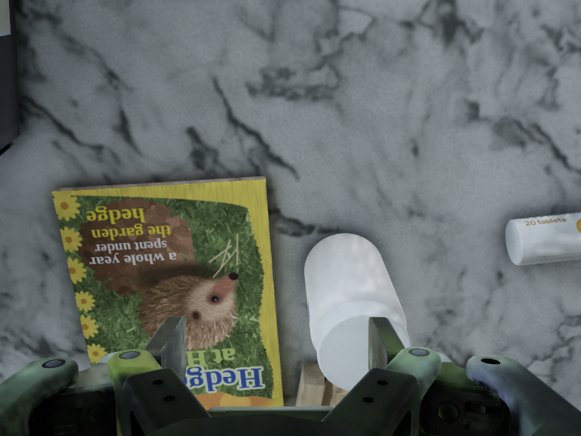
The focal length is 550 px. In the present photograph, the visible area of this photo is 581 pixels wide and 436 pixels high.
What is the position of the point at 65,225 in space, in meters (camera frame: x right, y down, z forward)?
(-0.138, 0.005, 0.339)

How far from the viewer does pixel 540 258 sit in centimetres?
33.3

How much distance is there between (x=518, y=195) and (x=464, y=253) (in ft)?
0.16

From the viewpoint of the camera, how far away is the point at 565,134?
0.33m

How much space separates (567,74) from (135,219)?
26.9cm

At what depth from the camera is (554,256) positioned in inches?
13.08

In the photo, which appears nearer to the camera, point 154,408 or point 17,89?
point 154,408

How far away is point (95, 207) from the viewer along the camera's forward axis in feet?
1.10

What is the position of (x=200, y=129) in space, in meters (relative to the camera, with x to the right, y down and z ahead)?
(-0.053, -0.052, 0.327)

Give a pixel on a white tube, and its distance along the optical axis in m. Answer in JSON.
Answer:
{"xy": [554, 244], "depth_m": 0.329}

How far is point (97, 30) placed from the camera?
30.5 cm

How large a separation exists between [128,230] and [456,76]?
21.6 cm

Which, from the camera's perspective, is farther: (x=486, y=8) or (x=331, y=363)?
(x=486, y=8)

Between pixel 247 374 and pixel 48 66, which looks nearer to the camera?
pixel 48 66

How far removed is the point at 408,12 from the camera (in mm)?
306

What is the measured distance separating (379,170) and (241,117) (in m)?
0.09

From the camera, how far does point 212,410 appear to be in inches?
5.00

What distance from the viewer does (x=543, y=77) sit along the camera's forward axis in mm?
321
